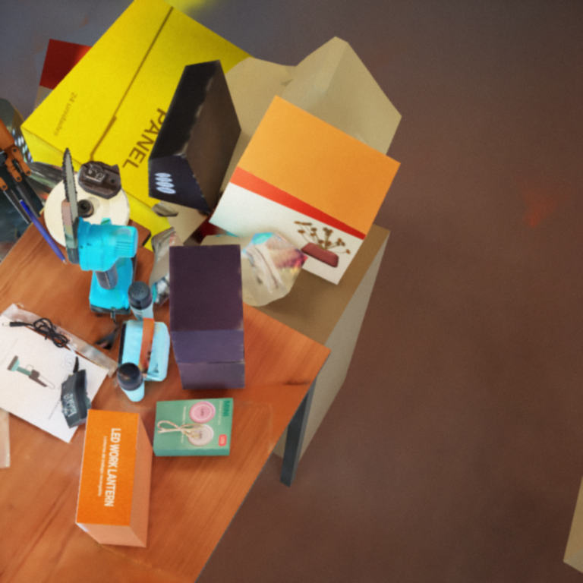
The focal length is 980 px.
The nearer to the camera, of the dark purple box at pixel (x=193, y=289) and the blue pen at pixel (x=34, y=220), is the dark purple box.
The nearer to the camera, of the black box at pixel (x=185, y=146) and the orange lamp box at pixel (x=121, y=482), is the orange lamp box.
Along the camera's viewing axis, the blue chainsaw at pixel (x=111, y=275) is 1.6 metres out.
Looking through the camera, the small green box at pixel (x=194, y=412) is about 1.6 metres away.
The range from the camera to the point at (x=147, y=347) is 1.6 metres.
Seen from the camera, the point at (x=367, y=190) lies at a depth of 1.6 metres.
